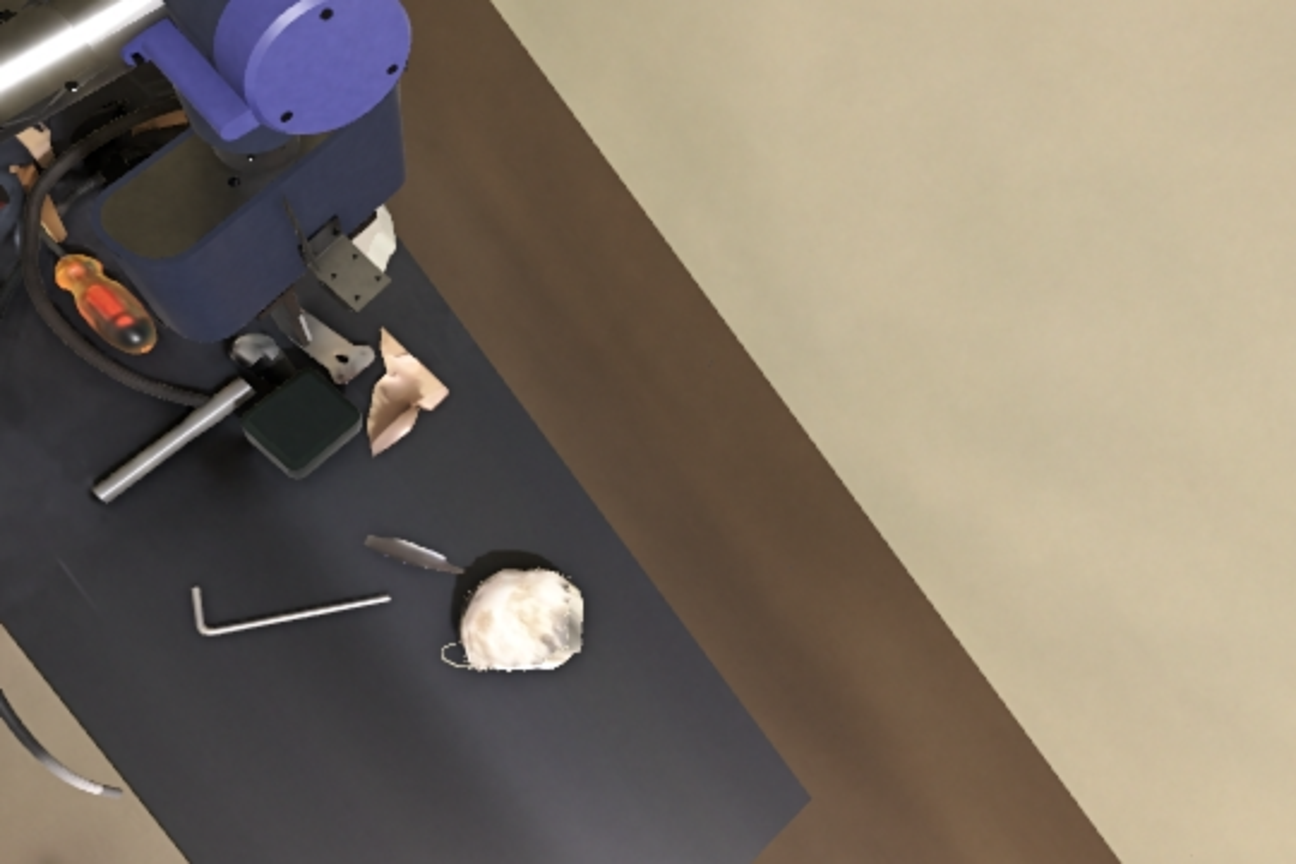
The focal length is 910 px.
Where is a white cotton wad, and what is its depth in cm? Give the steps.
Position in the image: (505, 625)
Endpoints: (460, 619), (583, 619)
Apparent size = 583 - 460 = 123 px
Real size ≈ 7.9 cm
Distance = focal length × real size / apparent size = 910 × 7.9 / 123 = 58.4 cm
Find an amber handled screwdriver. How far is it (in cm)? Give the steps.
Position in the image: (104, 306)
Endpoints: (48, 246), (150, 348)
Apparent size = √((150 - 48)² + (348 - 246)²) = 144 px
Real size ≈ 9.0 cm
Distance = focal length × real size / apparent size = 910 × 9.0 / 144 = 56.9 cm
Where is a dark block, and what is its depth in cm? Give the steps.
Position in the image: (289, 428)
Endpoints: (264, 455), (338, 391)
Apparent size = √((338 - 264)² + (455 - 391)²) = 98 px
Real size ≈ 5.8 cm
Distance = focal length × real size / apparent size = 910 × 5.8 / 98 = 53.9 cm
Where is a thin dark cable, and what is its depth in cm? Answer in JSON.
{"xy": [46, 757], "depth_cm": 54.4}
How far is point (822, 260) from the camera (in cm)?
46.2
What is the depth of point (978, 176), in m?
0.36
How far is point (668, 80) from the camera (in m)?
0.47
